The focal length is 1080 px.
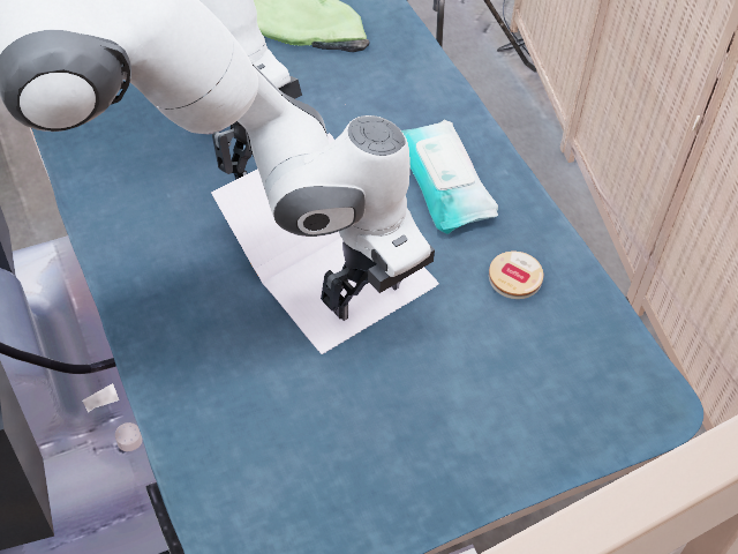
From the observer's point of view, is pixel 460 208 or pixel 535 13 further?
pixel 535 13

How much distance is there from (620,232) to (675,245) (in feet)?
0.885

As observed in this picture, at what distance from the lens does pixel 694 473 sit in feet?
0.943

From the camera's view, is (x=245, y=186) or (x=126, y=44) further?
(x=245, y=186)

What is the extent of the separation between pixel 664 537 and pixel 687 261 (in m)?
1.961

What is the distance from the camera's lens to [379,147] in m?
1.274

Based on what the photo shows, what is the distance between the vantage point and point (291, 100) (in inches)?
53.02

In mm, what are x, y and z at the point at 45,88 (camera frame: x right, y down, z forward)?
(-288, -168, 965)

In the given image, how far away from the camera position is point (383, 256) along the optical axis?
1.364 meters

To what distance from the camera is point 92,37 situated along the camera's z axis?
0.990 meters

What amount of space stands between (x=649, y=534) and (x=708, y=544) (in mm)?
89

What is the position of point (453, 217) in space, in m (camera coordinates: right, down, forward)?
(0.127, -0.089, 1.627)

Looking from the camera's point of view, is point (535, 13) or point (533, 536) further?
point (535, 13)

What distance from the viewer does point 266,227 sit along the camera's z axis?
1584mm

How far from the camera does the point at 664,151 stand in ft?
7.163

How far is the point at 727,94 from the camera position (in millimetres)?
1908

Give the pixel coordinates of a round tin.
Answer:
[528, 272]

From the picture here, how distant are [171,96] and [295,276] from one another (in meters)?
0.528
